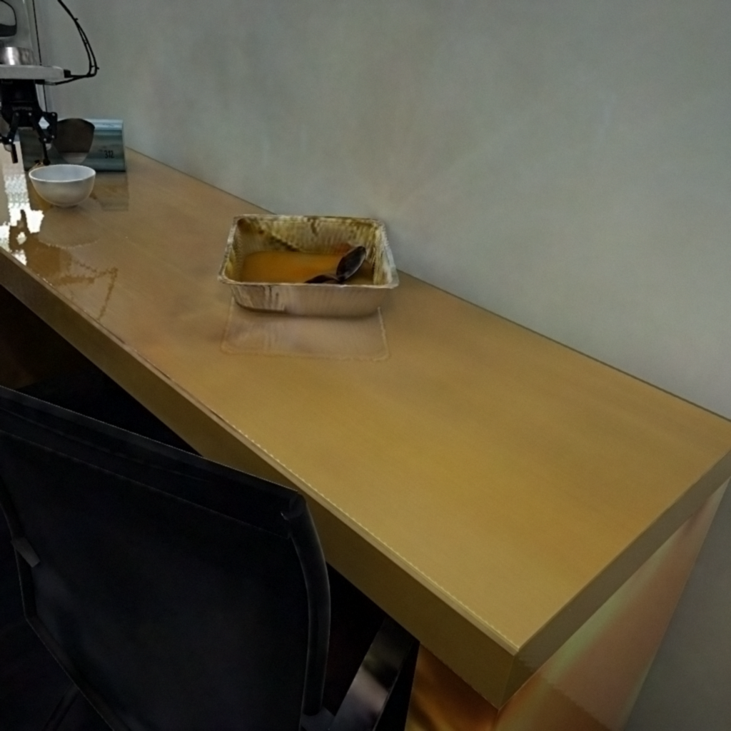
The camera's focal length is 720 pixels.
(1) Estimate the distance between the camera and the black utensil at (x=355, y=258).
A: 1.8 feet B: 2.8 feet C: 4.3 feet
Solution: C
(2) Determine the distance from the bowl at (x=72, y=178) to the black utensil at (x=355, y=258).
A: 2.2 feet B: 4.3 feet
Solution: A
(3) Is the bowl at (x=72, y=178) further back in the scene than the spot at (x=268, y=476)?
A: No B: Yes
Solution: B
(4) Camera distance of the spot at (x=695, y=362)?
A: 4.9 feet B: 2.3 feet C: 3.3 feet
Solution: C
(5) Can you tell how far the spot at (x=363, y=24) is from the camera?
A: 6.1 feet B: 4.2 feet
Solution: B
